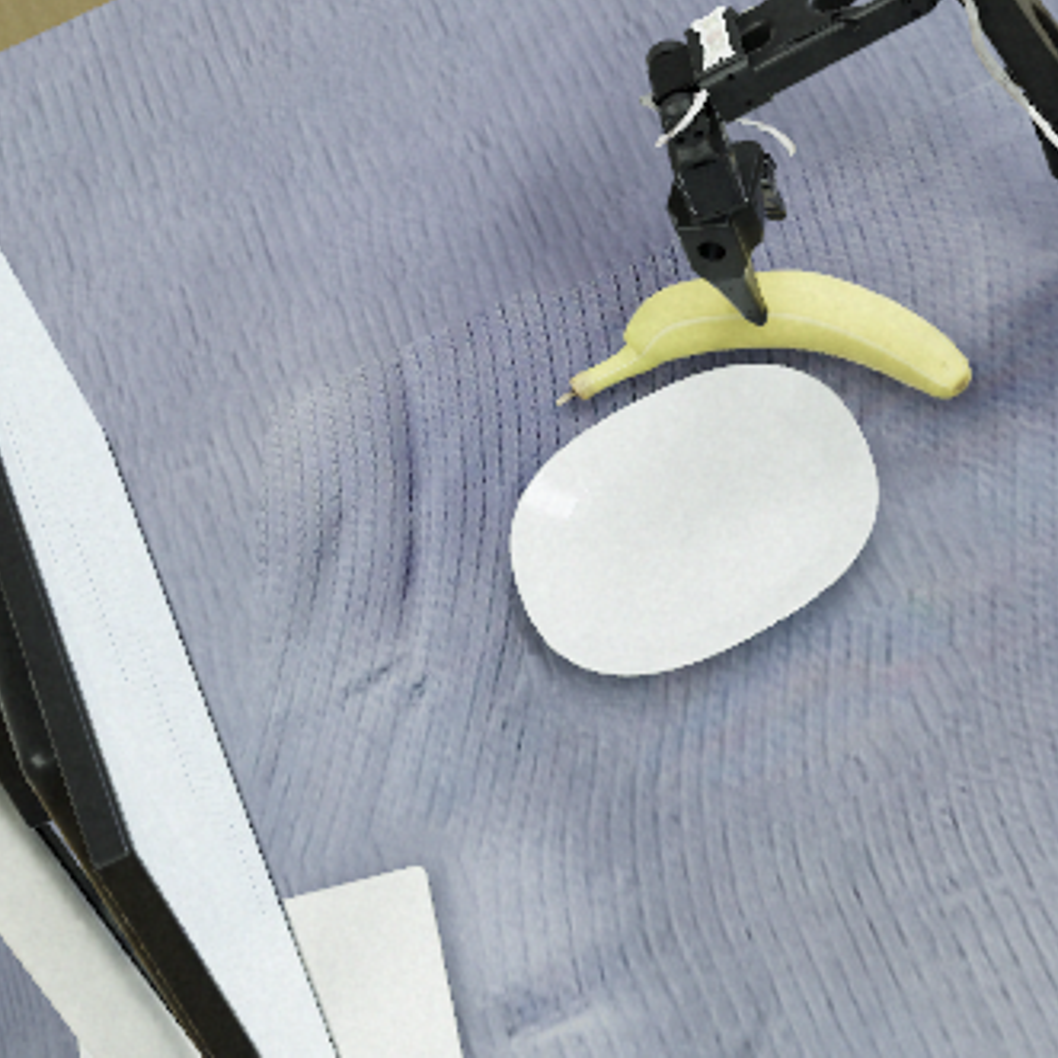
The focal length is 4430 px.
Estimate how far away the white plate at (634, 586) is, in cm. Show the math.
Actual span ≈ 20.1 cm
Edge pixels: (524, 603), (862, 434)
Apparent span = √((862 − 524)² + (603 − 434)²) = 378 px
Depth = focal length × actual span / apparent span = 4430 × 20.1 / 378 = 235.6 cm
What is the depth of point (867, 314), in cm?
239.0
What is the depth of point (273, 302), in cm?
262.7
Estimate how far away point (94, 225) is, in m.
2.739
